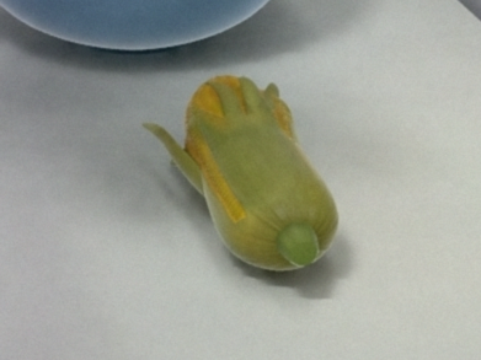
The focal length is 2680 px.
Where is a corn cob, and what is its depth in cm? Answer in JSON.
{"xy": [234, 121], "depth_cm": 119.1}
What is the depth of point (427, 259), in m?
1.165
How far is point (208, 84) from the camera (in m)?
1.236
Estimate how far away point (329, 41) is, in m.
1.424
